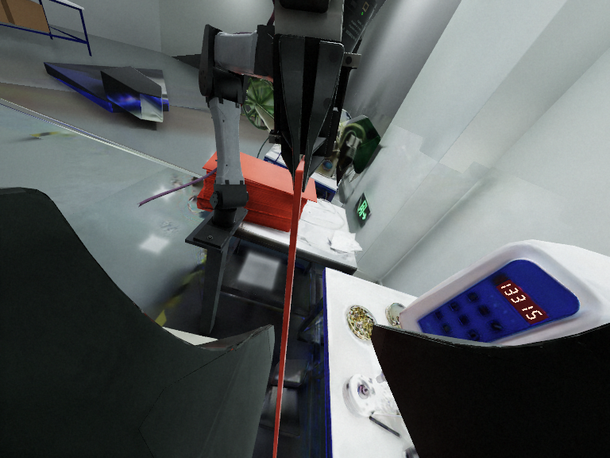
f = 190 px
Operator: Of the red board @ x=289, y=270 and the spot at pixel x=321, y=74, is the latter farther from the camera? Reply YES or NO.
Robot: YES
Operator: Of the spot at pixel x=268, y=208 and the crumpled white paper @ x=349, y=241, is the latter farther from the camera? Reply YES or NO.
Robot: YES
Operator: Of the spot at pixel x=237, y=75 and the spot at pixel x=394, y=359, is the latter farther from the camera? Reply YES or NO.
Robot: NO
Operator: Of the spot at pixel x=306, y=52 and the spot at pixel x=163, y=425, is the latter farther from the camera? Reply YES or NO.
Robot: NO
